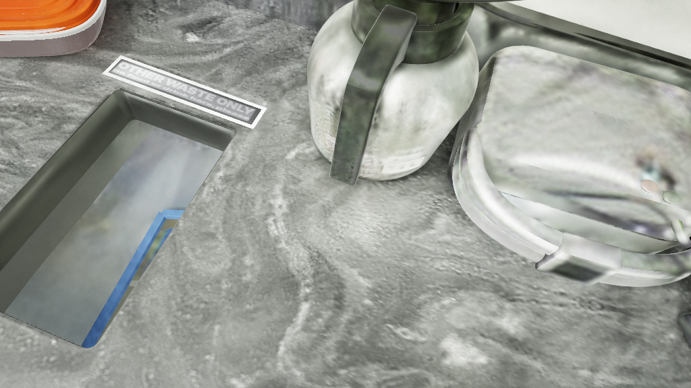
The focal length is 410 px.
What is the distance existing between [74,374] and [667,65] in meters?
0.60

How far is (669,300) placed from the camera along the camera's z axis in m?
0.39

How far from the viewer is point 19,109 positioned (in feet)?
1.37

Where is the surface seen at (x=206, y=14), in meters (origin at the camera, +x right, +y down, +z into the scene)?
(-0.176, -0.229, 0.522)

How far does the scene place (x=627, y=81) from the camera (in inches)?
15.59

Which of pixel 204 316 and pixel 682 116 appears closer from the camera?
pixel 204 316

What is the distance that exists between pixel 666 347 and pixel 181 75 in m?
0.55

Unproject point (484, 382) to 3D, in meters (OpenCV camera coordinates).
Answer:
(0.112, 0.153, 0.331)

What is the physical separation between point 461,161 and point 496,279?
11.8 cm

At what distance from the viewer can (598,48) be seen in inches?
16.63

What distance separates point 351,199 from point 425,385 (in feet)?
0.58

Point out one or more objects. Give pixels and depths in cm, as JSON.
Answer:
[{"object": "orange lidded food container", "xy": [84, 40], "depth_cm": 45.2}, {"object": "silver coffee pot", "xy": [402, 72], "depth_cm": 31.9}]

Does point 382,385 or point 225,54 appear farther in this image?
point 225,54

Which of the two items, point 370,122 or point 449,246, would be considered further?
point 449,246

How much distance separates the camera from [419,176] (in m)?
0.43

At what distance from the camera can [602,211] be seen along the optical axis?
35.2 centimetres

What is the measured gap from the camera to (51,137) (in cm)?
40.5

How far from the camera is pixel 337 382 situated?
320mm
